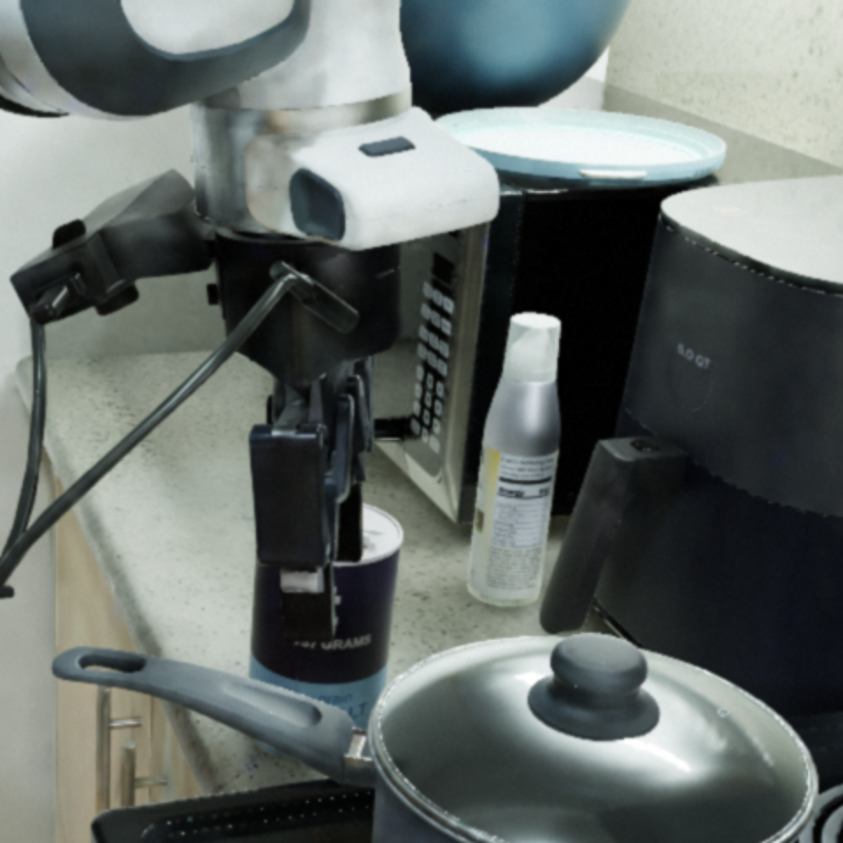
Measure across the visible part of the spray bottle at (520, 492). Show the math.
Actual size ≈ 5.1 cm
Endpoints: (478, 487), (551, 496)
Size in the image = √((551 − 478)² + (496 − 487)²) = 74 px
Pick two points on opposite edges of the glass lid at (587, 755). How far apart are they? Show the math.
Actual size ≈ 18.8 cm
Endpoints: (385, 688), (804, 827)
Size in the image = √((804 − 385)² + (827 − 688)²) = 441 px
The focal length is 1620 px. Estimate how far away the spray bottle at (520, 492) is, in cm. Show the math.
Distance = focal length × actual size / size in the image = 1620 × 5.1 / 74 = 111.6 cm
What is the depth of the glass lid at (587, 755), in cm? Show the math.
Distance = focal length × actual size / size in the image = 1620 × 18.8 / 441 = 69.1 cm
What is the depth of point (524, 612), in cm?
115.8
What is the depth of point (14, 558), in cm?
55.5
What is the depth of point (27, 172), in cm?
155.6
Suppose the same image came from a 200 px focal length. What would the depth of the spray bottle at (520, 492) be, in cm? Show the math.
Distance = focal length × actual size / size in the image = 200 × 5.1 / 74 = 13.8 cm
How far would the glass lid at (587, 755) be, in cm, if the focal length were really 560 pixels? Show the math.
Distance = focal length × actual size / size in the image = 560 × 18.8 / 441 = 23.9 cm
